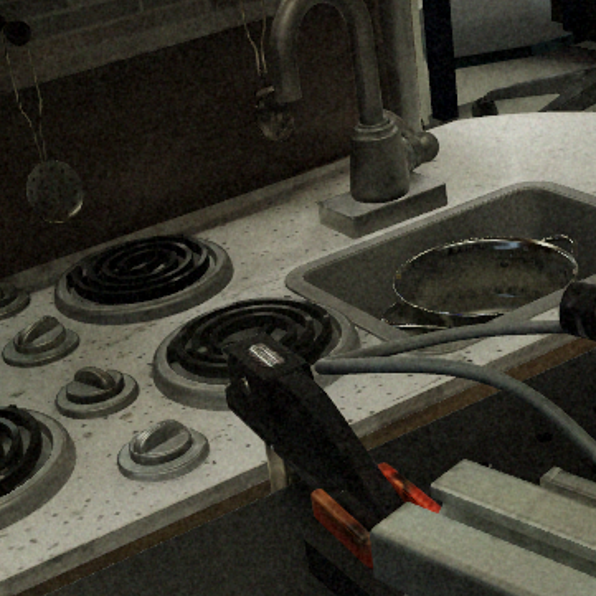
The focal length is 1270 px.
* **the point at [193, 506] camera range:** 69 cm
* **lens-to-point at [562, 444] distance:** 41 cm
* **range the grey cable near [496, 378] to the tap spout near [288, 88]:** 56 cm
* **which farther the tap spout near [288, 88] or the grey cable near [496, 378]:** the tap spout
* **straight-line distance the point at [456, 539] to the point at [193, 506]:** 40 cm
